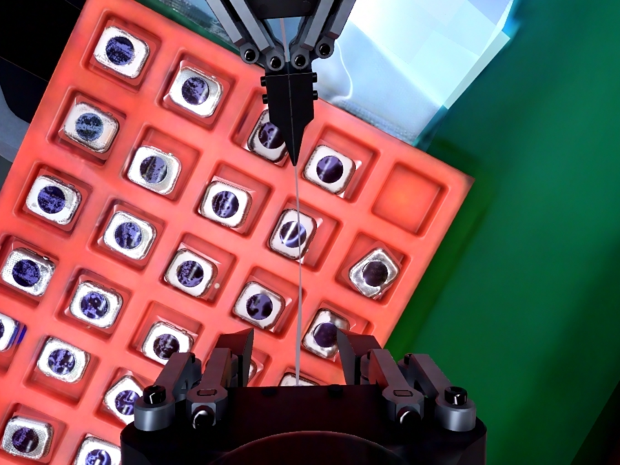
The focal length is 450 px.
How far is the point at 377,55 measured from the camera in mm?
453

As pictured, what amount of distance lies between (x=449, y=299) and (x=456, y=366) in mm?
72

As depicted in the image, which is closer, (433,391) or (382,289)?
(433,391)

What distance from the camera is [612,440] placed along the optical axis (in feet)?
1.65

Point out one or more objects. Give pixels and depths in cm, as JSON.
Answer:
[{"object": "translucent sheet", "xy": [457, 50], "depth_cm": 45.3}, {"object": "watch", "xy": [92, 294], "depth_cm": 43.1}, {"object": "pale pink strip", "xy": [298, 335], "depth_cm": 29.8}]

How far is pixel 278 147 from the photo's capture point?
0.43m

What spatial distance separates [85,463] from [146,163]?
303mm

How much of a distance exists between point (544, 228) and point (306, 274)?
0.835 feet

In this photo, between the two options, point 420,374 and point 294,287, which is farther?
point 294,287

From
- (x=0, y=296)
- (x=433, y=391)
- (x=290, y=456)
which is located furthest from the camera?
(x=0, y=296)

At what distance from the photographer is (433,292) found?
18.83 inches

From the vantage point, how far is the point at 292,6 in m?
0.21

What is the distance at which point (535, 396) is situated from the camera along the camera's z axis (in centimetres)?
49.5

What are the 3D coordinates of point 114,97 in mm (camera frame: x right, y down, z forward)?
(-181, -125, 416)

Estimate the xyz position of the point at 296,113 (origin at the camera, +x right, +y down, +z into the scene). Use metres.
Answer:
(-0.008, -0.065, 0.249)

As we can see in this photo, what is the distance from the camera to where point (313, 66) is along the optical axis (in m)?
0.45

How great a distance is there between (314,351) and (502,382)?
0.21 meters

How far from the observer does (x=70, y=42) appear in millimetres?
410
